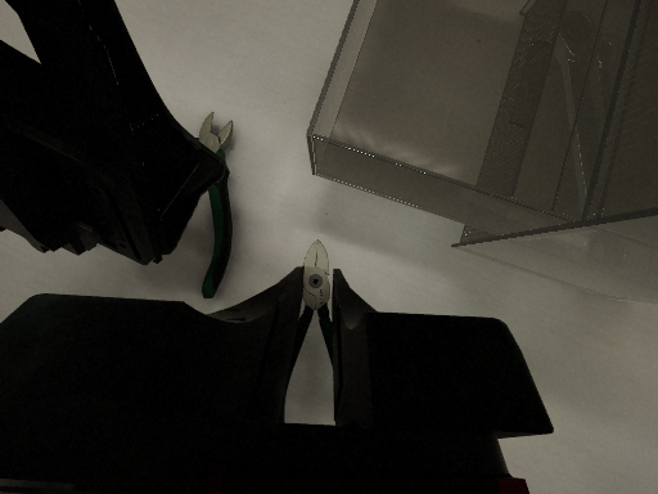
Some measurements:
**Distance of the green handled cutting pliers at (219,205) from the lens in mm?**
210 mm

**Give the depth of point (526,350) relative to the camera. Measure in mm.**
217 mm

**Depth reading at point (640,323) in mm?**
220 mm

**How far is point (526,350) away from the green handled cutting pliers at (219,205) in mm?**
301 mm

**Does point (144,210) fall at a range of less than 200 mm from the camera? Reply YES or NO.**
YES

